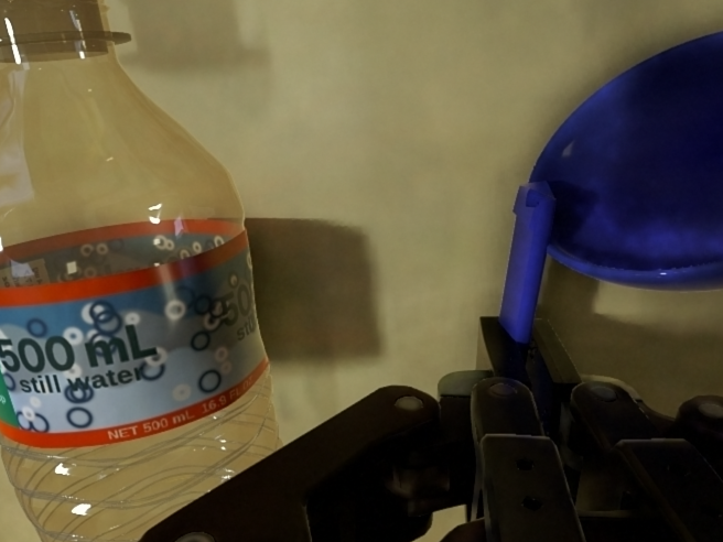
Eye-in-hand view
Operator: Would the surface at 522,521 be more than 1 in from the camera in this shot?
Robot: Yes.
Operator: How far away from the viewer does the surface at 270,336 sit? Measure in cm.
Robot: The surface at 270,336 has a depth from the camera of 18.9 cm.
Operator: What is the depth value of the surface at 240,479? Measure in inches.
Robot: The z-distance from the camera to the surface at 240,479 is 3.8 in.
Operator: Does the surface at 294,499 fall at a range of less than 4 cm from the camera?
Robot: No.
